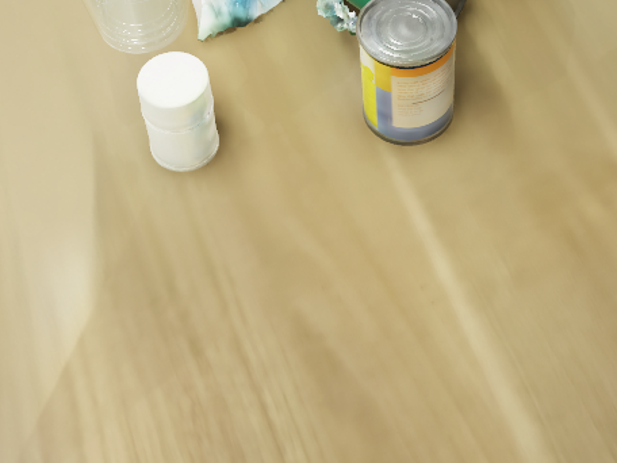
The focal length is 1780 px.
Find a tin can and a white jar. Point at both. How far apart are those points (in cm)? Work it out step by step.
Tin can: at (417, 76), depth ≈ 83.9 cm
White jar: at (168, 119), depth ≈ 85.3 cm
Gap across the image ≈ 11.9 cm
Depth gap = 85.3 − 83.9 = 1.4 cm
Straight-line distance = √(gap across the image² + depth gap²) = √(11.9² + 1.4²) = 12.0 cm
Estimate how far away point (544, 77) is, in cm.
90.0
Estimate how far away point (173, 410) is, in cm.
81.2
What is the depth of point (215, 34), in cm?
93.8
